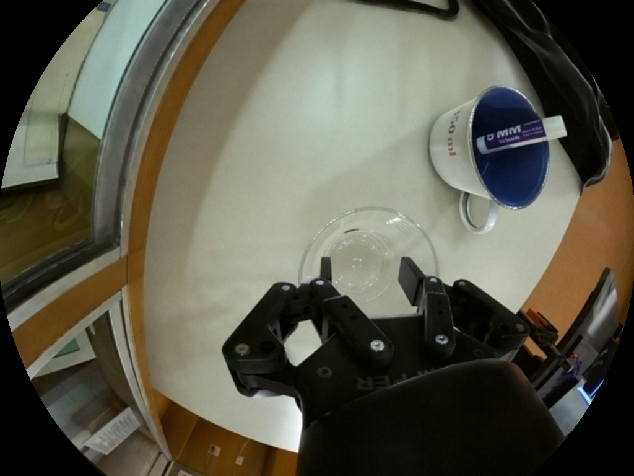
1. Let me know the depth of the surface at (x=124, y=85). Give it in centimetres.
7.7
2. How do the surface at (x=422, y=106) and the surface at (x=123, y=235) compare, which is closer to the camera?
surface at (x=123, y=235)
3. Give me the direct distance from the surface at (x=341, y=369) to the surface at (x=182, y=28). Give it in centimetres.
21.9
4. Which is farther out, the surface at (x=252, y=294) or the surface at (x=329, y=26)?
surface at (x=252, y=294)
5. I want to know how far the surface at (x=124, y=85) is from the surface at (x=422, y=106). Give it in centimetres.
25.7
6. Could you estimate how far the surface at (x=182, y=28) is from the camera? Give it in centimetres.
8.3
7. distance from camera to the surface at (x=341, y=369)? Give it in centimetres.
6.7
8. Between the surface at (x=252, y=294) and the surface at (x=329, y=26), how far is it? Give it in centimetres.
33.2
